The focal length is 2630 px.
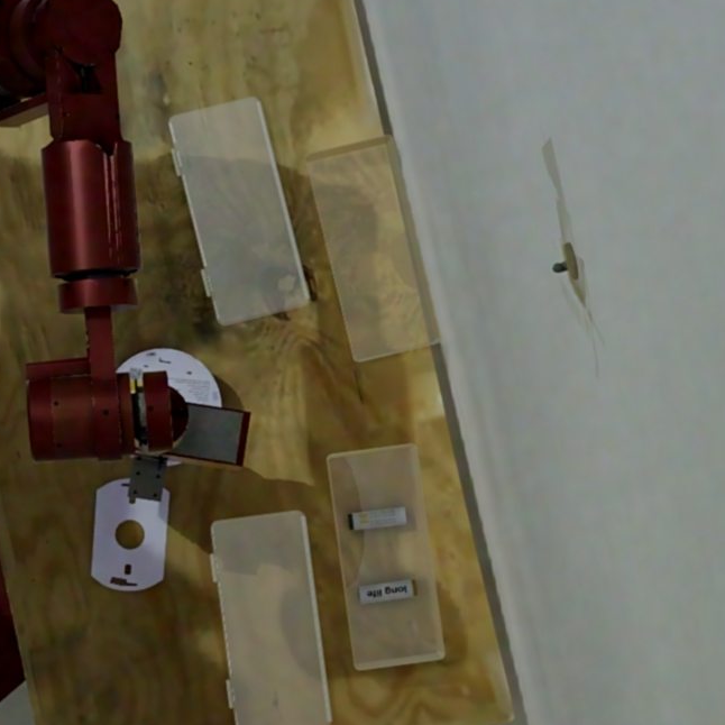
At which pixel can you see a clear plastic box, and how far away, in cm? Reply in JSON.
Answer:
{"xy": [348, 179], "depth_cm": 223.3}

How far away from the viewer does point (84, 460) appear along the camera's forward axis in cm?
221.1

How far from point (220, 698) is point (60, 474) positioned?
0.23 metres

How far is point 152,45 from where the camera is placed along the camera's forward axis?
223.1 centimetres

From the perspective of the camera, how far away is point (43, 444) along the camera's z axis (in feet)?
6.03

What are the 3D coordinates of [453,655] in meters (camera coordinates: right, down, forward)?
(0.077, 0.247, 2.220)

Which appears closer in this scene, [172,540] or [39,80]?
[39,80]

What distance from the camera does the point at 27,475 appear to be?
2.21 meters

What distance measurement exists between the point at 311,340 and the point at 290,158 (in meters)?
0.16

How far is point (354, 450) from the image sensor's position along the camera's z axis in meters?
2.22

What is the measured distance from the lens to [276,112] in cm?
223.5

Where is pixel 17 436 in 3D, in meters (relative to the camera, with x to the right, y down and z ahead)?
(-0.291, 0.062, 2.208)

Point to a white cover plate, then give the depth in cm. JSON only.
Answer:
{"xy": [144, 577], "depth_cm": 220.6}

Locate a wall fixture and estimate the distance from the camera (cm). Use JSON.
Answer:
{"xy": [570, 250], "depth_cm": 142.1}

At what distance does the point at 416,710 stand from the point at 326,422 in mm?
254

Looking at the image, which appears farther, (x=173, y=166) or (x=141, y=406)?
(x=173, y=166)

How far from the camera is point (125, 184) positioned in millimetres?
1858

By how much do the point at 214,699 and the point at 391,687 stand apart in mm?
148

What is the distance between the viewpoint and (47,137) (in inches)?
87.49

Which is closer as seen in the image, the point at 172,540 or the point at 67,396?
the point at 67,396
